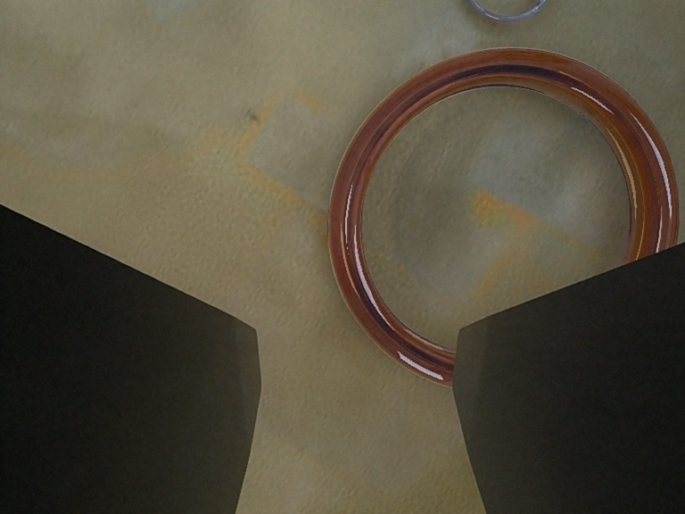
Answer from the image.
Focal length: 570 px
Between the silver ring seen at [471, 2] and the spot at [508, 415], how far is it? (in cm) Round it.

10 cm

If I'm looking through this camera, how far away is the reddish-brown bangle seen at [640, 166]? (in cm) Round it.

12 cm

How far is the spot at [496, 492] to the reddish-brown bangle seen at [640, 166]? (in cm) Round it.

8 cm

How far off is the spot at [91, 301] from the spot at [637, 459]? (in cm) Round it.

4 cm

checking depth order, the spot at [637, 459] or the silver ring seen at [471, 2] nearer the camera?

the spot at [637, 459]

